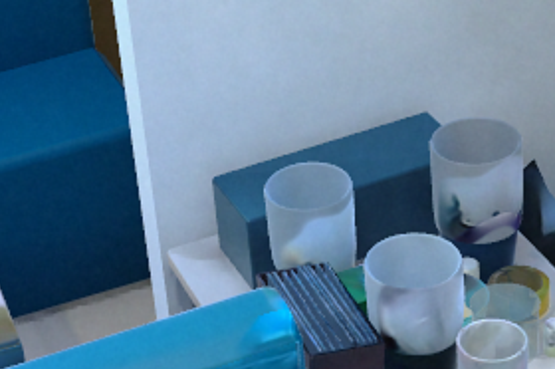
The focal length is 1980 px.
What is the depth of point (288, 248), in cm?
311.2
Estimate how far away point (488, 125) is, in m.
3.207
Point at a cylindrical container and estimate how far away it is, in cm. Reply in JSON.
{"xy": [470, 173], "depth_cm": 310.5}
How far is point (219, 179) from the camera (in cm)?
333.6
